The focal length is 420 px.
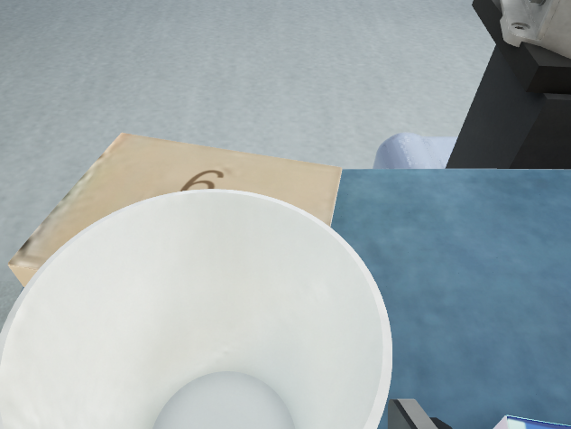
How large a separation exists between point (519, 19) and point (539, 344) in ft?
1.143

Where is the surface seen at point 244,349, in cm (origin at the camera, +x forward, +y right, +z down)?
(14.0, -1.4, 4.5)

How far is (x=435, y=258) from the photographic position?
0.247 metres

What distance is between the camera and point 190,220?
10.7 cm

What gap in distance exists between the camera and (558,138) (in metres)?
0.407

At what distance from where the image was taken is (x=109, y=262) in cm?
10.0

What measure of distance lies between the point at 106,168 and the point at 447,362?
0.188 m

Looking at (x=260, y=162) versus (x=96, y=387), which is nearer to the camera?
(x=96, y=387)

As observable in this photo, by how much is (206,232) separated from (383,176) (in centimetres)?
20.9

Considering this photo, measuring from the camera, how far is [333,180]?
201mm

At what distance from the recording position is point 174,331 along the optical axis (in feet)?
0.420

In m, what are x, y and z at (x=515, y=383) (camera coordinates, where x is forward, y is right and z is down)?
(0.198, 0.106, 0.078)

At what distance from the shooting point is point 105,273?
0.329ft

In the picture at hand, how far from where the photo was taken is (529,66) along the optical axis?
1.261 feet

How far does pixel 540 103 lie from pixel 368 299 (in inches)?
15.23

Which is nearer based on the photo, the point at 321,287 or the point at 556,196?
the point at 321,287

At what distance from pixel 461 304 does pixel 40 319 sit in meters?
0.204

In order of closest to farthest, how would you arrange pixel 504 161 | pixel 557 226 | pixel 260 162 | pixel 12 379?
1. pixel 12 379
2. pixel 260 162
3. pixel 557 226
4. pixel 504 161

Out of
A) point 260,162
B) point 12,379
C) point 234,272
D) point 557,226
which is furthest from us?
point 557,226

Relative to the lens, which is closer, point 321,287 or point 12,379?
point 12,379

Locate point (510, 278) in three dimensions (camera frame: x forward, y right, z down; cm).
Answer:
(24.0, 12.5, 3.6)

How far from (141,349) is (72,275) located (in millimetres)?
39

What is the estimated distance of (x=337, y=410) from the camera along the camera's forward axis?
0.095 m
